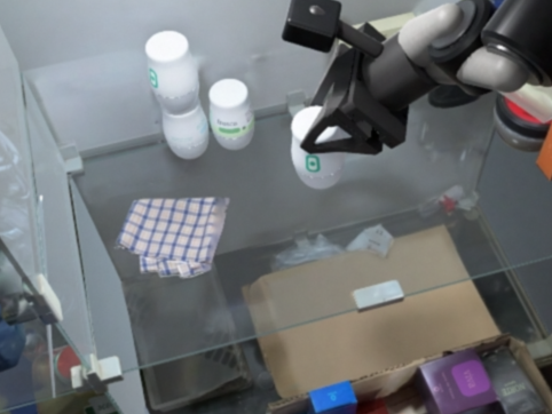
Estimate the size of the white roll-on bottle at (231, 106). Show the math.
Physical size ≈ 6.9 cm
Opposite edges: (231, 78), (231, 138)
Size in pixels = 138 - 78 = 60 px
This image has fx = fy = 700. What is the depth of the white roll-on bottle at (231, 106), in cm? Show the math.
Distance = focal length × physical size / size in pixels = 700 × 6.9 / 60 = 80.5 cm
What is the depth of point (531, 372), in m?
0.874
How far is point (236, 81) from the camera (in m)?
0.831
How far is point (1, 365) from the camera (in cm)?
73.1
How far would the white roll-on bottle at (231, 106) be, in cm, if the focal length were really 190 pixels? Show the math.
Distance = focal length × physical size / size in pixels = 190 × 6.9 / 60 = 21.9 cm
